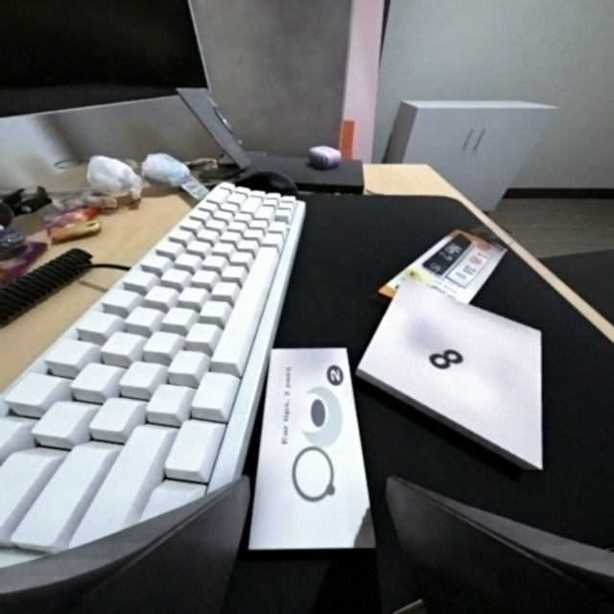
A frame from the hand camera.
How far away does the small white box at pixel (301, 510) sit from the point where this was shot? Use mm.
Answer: 88
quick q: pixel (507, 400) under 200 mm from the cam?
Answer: Yes.
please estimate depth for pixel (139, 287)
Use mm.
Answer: 143
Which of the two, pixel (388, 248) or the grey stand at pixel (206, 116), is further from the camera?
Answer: grey stand at pixel (206, 116)
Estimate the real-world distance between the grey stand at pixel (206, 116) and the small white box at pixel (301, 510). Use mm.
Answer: 503
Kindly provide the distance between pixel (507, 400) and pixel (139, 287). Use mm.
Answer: 235
